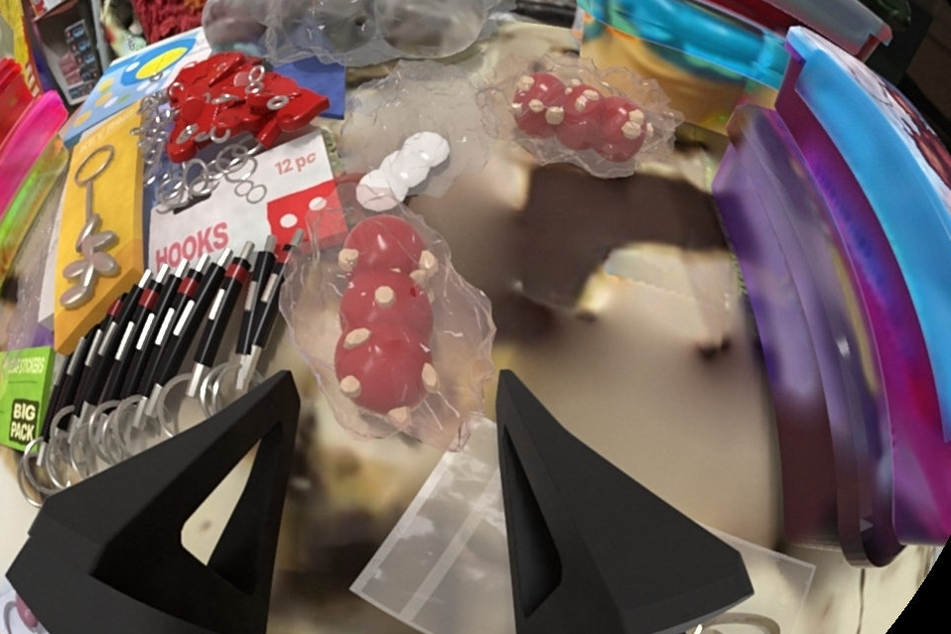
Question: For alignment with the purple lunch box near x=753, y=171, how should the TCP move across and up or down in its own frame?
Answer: It's 13.9cm to the right and 5.6cm up in the gripper's frame.

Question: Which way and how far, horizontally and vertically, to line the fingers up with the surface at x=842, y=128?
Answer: 14.6cm to the right and 8.4cm up.

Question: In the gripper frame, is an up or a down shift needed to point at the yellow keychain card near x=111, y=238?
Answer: In the tool frame, pointing straight at the yellow keychain card near x=111, y=238 requires the gripper to move up.

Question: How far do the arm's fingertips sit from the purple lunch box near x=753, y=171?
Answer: 15.7cm in a straight line.

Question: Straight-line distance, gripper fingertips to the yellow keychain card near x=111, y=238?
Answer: Distance is 13.6cm.

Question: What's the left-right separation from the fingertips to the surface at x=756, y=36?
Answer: Should be 16.9cm to the right.

